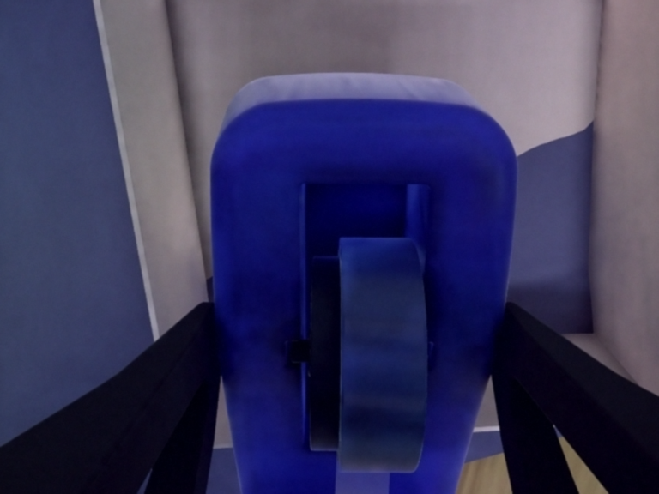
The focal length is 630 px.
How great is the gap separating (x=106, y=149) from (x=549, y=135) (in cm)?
16.0

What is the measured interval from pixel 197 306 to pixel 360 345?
3.6cm

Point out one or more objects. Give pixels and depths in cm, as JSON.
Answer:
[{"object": "tape roll", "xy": [386, 404], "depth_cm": 9.4}]

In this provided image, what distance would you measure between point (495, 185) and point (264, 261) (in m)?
0.04

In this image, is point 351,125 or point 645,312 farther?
point 645,312

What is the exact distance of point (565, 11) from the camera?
0.697 ft

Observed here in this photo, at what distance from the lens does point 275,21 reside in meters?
0.21

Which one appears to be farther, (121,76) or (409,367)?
(121,76)

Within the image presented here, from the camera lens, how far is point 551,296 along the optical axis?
0.789 feet

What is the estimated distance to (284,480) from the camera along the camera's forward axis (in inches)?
5.67

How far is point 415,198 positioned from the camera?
0.12 meters

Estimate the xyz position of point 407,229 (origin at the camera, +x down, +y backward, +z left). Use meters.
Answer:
(-0.004, -0.128, -0.016)

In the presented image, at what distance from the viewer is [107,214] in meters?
0.23

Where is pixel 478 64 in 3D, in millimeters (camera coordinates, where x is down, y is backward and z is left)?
(-63, -218, -52)

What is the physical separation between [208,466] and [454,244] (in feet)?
0.19

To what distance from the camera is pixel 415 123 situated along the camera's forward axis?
98mm

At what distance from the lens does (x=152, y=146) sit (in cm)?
18.3
